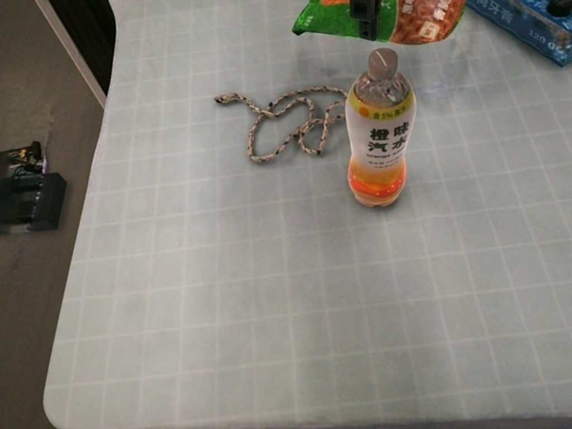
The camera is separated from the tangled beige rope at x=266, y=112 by 666 mm.
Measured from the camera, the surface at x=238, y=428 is 486 mm away.
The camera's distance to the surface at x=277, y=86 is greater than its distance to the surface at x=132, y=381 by 184 mm.
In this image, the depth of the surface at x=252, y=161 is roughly 643 mm.
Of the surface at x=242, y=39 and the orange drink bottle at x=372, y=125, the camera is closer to the orange drink bottle at x=372, y=125.
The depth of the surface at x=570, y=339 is 486 mm.
